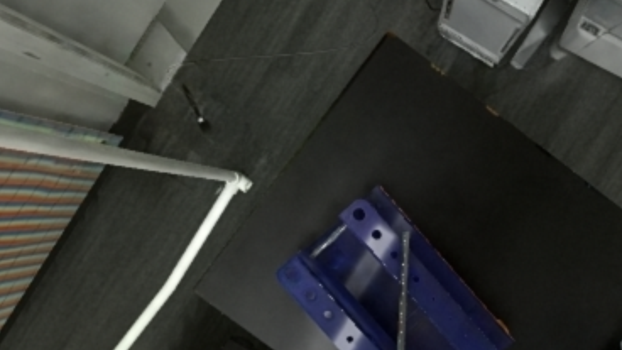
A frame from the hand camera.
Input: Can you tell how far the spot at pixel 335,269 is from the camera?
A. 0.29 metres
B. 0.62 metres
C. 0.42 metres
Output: C
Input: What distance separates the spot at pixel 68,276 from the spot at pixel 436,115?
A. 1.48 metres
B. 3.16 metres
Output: A
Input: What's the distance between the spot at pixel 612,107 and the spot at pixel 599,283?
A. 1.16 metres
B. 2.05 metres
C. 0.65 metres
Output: A
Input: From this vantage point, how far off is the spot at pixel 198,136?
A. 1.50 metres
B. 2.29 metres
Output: A
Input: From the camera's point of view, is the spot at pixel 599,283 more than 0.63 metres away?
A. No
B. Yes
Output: A
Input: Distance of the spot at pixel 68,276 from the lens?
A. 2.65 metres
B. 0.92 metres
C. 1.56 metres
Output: C
